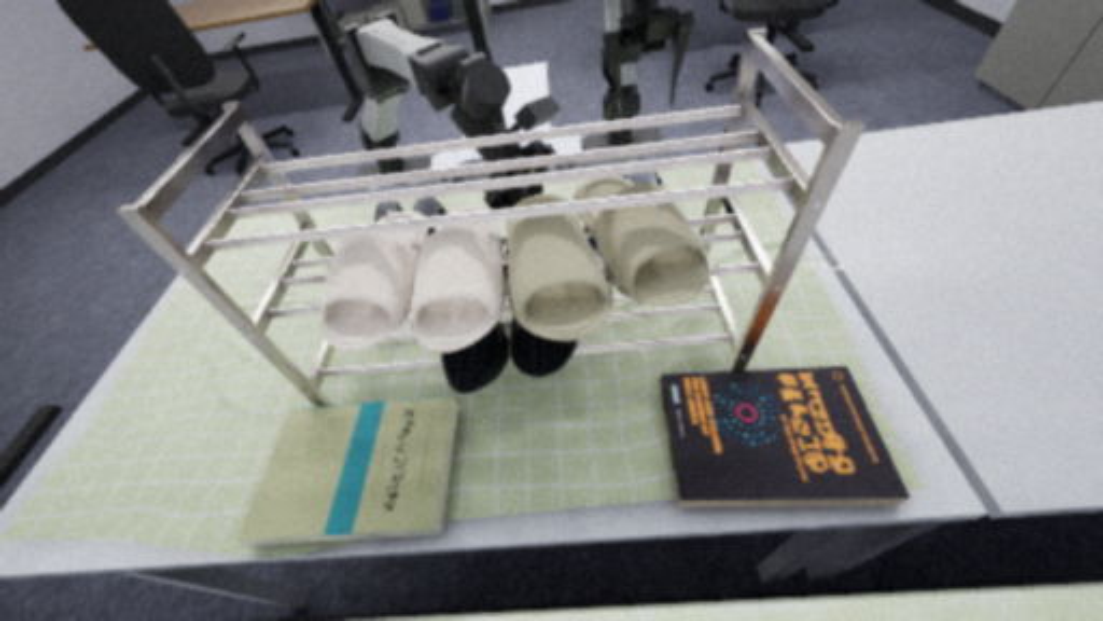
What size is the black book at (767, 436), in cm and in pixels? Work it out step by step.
True size ~ 25.6 cm
Edges: (667, 436), (881, 436)
Size in pixels = 881 - 667 = 214 px
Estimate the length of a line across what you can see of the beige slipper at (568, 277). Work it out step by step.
True size ~ 10.9 cm
Edges: (508, 277), (606, 277)
Size in pixels = 606 - 508 = 98 px
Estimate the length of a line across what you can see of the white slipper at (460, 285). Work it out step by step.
True size ~ 10.4 cm
Edges: (413, 285), (506, 285)
Size in pixels = 506 - 413 = 93 px
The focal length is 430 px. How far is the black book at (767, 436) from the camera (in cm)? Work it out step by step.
Depth = focal length * true size / size in pixels = 430 * 25.6 / 214 = 51.4 cm
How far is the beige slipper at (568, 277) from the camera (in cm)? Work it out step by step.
Depth = focal length * true size / size in pixels = 430 * 10.9 / 98 = 47.8 cm
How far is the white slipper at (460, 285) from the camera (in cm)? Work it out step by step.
Depth = focal length * true size / size in pixels = 430 * 10.4 / 93 = 48.1 cm
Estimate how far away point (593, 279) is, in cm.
46.3
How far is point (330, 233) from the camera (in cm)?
45.9
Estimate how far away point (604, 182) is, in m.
0.607
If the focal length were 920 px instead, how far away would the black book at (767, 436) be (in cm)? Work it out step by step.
Depth = focal length * true size / size in pixels = 920 * 25.6 / 214 = 110.1 cm
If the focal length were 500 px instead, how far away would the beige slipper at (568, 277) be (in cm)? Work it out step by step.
Depth = focal length * true size / size in pixels = 500 * 10.9 / 98 = 55.6 cm
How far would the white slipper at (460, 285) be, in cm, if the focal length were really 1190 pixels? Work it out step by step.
Depth = focal length * true size / size in pixels = 1190 * 10.4 / 93 = 133.1 cm
